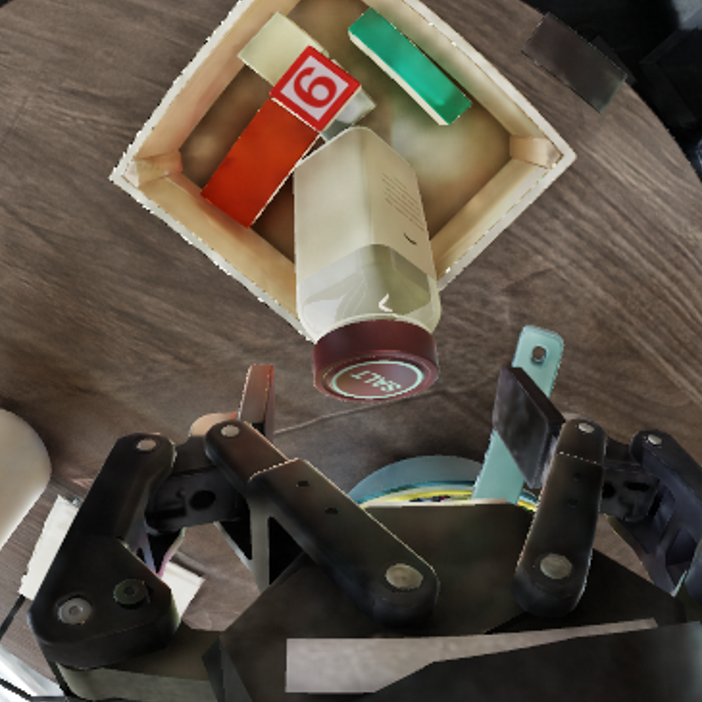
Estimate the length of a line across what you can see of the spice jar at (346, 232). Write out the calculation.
Physical size ≈ 5.3 cm
Endpoints: (294, 237), (426, 226)
Size in the image = √((426 − 294)² + (237 − 226)²) = 132 px
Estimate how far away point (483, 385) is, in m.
0.287
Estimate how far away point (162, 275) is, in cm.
28.5
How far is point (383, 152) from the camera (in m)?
0.200
